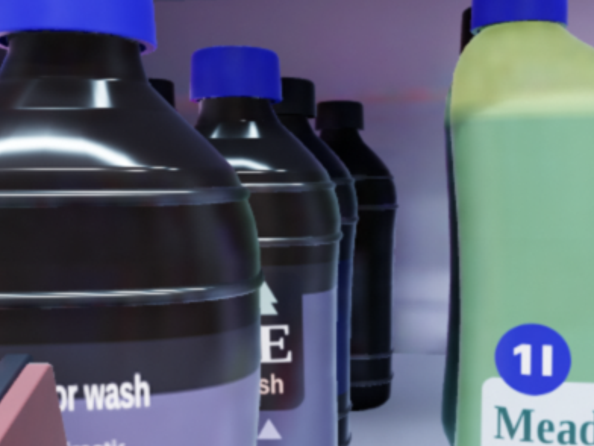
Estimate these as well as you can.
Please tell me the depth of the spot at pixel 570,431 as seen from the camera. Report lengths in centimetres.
Maybe 22.5 centimetres.

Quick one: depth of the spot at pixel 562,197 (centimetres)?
About 21.8 centimetres from the camera.

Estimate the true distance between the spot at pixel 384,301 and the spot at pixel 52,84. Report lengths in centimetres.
I'd say 32.6 centimetres.

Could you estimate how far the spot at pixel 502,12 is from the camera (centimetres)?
Depth: 22.6 centimetres.

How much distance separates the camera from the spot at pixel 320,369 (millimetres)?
243 millimetres.

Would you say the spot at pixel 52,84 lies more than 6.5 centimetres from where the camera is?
Yep

